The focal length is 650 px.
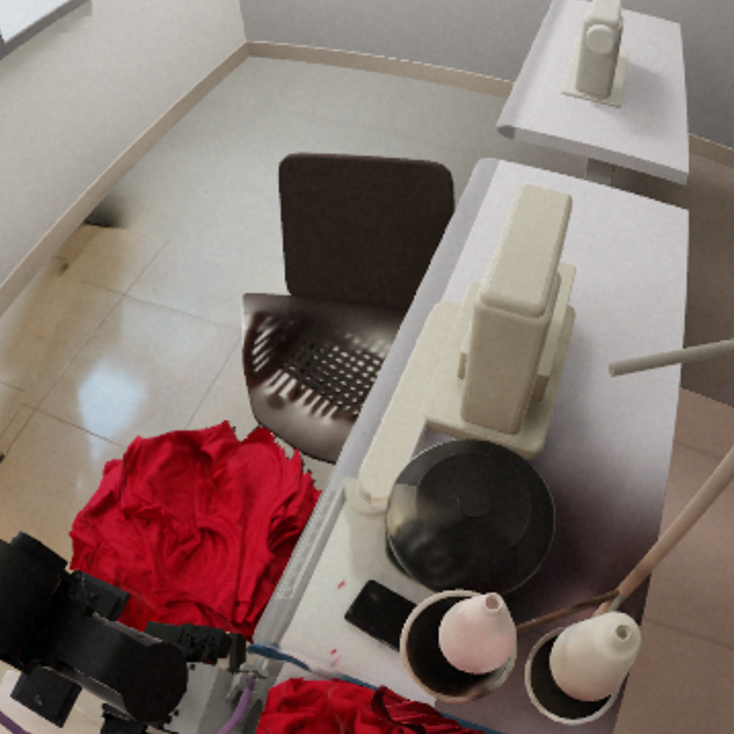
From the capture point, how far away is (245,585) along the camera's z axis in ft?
3.503

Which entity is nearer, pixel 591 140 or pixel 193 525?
pixel 193 525

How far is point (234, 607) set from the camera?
3.522ft

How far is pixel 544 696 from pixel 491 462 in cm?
36.2

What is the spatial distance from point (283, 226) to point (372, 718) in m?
1.159

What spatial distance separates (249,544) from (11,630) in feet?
2.473

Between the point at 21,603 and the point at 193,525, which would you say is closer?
the point at 21,603

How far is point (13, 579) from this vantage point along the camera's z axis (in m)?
0.365

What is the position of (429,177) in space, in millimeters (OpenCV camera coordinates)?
(138, -411, 1376)

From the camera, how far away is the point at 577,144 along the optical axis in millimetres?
1584

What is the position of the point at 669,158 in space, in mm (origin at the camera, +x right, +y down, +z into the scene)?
(790, -556, 1539)

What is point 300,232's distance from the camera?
1.532m

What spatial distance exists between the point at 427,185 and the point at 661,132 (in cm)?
76.9

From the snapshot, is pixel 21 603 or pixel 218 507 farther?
pixel 218 507

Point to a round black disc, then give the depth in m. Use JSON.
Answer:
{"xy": [484, 546], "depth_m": 0.844}

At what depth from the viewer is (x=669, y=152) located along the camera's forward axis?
1558 millimetres

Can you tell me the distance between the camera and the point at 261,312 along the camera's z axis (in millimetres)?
1631

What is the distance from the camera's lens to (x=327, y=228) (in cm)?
151.0
